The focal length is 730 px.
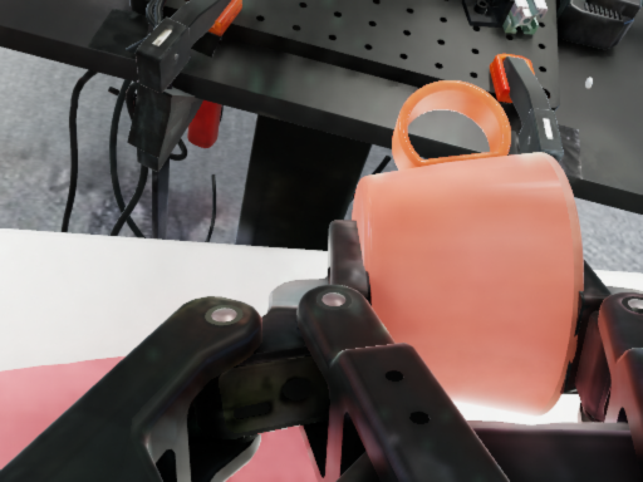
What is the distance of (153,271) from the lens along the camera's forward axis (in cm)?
41.0

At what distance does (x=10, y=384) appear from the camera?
0.966 ft

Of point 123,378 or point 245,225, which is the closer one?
point 123,378

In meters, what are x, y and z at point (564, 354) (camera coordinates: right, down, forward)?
(0.046, 0.021, 0.139)

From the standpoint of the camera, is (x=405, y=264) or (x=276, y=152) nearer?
(x=405, y=264)

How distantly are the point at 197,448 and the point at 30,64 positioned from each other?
1489 millimetres

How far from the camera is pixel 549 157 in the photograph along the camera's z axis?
0.155 metres

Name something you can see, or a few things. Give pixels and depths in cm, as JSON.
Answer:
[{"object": "orange cup", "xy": [489, 265], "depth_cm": 13.8}]

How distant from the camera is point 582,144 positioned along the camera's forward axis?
0.511m

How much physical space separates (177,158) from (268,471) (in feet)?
1.177

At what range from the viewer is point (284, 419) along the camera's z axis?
125mm

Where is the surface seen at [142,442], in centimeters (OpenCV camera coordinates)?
(-2.2, 2.5, 9.0)

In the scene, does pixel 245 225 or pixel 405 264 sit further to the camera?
pixel 245 225

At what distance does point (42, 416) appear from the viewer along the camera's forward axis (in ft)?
0.952

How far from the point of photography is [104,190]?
131.9cm

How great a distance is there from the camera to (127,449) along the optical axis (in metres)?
0.088

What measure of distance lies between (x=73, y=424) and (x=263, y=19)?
44.6 cm

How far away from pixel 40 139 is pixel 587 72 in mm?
1076
